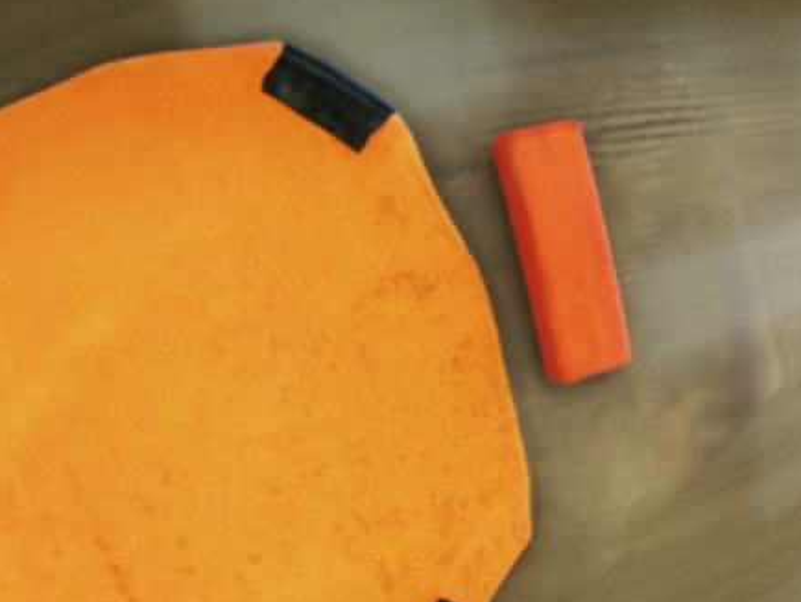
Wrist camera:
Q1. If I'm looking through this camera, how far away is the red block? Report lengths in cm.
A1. ~18.6 centimetres

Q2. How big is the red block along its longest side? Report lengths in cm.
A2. ~8.6 centimetres

